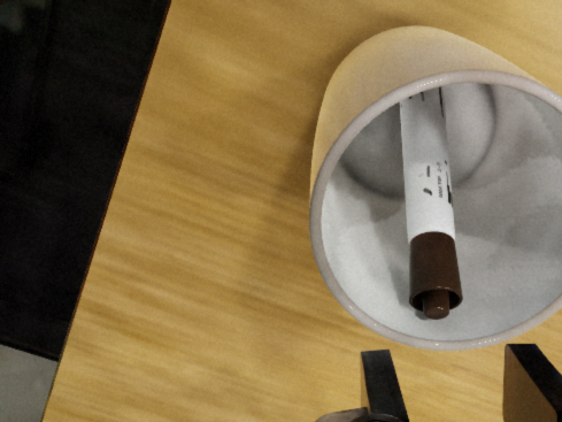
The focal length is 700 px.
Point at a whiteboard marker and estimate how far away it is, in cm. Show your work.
Position in the image: (416, 114)
Edges: (403, 165), (449, 163)
Span in the image = √((449 - 403)² + (165 - 163)²) = 46 px
True span ≈ 1.7 cm
Depth = focal length · true span / span in the image = 700 · 1.7 / 46 = 25.9 cm
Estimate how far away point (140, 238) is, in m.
0.341
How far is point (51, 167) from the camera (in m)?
1.144
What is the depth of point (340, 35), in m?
0.299
